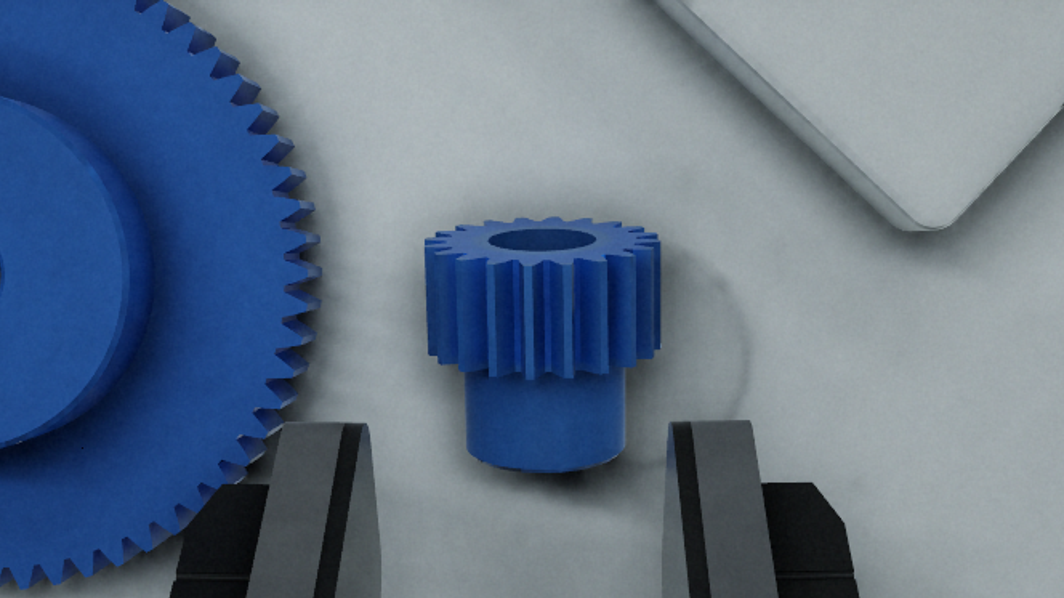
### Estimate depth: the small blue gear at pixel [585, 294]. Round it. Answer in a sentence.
The camera is 16 cm from the small blue gear at pixel [585, 294].

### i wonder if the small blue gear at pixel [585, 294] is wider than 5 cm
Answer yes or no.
no

